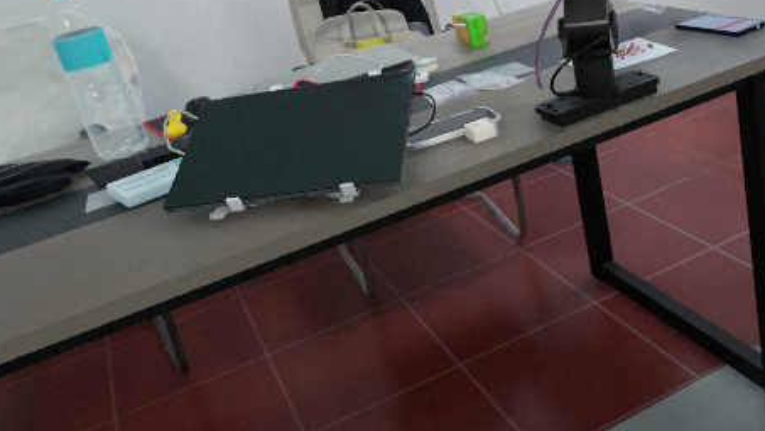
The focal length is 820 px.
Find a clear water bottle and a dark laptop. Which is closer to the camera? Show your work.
Clear water bottle: pixel (120, 117), depth ≈ 150.7 cm
Dark laptop: pixel (313, 142), depth ≈ 119.9 cm
Depths: 119.9 < 150.7
Closer to the camera: dark laptop
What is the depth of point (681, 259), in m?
2.257
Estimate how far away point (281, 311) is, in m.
2.417
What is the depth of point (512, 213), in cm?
272.6
